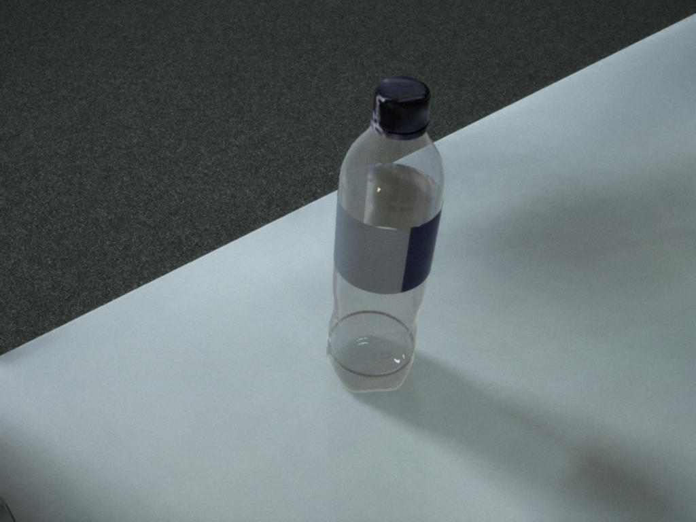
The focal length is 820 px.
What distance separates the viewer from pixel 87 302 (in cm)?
182.2

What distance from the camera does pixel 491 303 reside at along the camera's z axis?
634 millimetres

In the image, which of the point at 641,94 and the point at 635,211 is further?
the point at 641,94

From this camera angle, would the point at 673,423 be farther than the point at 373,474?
Yes

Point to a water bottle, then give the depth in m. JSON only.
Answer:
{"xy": [391, 245], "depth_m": 0.462}

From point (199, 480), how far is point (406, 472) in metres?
0.129

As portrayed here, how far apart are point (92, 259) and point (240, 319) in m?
1.413

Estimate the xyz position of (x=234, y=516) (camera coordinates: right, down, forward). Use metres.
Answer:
(-0.068, 0.153, 0.491)

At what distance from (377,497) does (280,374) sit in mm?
114

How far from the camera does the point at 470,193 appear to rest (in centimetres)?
73.2

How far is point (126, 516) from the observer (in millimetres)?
487

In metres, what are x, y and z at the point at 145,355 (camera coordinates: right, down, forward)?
(-0.142, 0.067, 0.576)

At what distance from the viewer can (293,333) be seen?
0.599 metres

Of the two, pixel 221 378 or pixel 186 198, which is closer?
pixel 221 378

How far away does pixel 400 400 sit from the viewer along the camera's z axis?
0.561 metres

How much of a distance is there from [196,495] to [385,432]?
128 mm

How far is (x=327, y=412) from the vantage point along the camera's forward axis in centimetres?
55.0

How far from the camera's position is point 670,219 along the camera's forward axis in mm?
723
